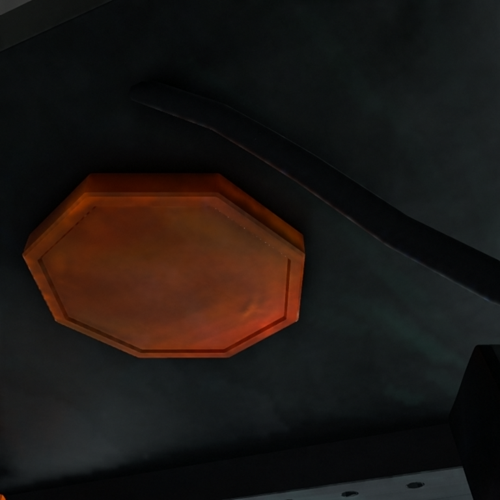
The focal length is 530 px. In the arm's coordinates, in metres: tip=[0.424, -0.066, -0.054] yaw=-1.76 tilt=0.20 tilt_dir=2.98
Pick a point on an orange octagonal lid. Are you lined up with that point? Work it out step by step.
Orange octagonal lid: at (212, 271)
Where the gripper would land: (224, 247)
Error right in the image ≈ -0.003 m
Error up in the image ≈ -0.008 m
Image right, in the arm's axes = (cos(yaw), sin(yaw)) = (cos(-1.76), sin(-1.76)) = (-0.188, -0.982)
Image up, in the arm's axes = (-sin(yaw), cos(yaw)) = (0.982, -0.188)
Move = error right × image right + error up × image up = -0.003 × (-0.188, -0.982) + (-0.008) × (0.982, -0.188) = (-0.007, 0.004) m
Target = tip + move = (0.424, -0.066) + (-0.007, 0.004) = (0.417, -0.062) m
Distance to move = √((-0.007)² + 0.004²) = 0.008 m
Lined up (within 0.02 m)? 0.008 < 0.02, so yes
